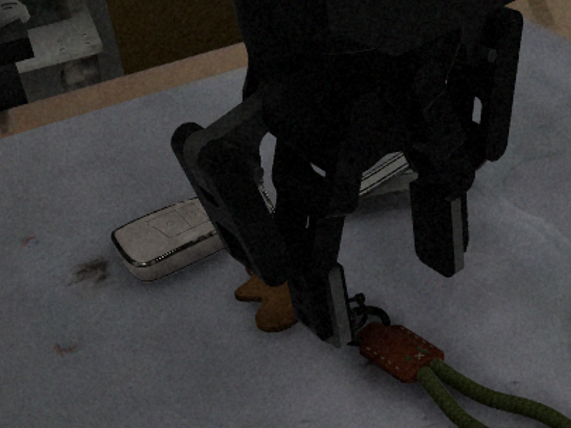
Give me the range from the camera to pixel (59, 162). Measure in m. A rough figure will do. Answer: 0.56 meters
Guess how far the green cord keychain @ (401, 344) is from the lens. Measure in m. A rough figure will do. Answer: 0.37 meters
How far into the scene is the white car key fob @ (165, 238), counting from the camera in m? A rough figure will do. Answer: 0.45 meters
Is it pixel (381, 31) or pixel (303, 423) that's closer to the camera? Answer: Pixel (381, 31)
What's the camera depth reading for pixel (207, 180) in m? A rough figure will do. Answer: 0.28 meters
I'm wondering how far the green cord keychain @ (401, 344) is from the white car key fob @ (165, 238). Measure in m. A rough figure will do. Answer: 0.14 meters
